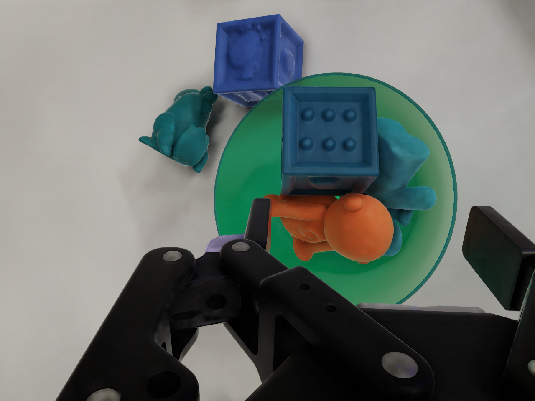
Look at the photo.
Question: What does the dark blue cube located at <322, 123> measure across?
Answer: Around 2.1in

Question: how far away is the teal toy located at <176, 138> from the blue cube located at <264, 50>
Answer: Around 4.1in

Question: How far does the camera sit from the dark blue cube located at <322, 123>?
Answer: Around 9.4in

